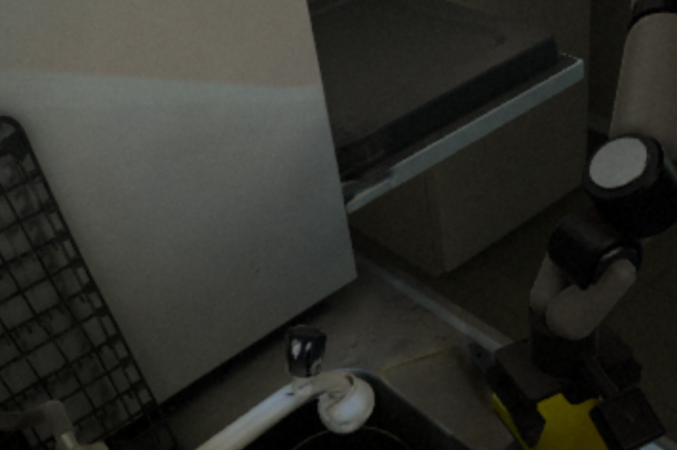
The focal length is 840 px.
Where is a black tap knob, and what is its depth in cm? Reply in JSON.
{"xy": [303, 356], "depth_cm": 59.4}
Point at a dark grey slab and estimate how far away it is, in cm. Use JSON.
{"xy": [449, 73], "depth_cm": 119.9}
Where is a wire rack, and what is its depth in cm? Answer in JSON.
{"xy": [12, 141], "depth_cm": 73.3}
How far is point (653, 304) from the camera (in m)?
2.381
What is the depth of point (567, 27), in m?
2.413
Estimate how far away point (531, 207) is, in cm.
266.1
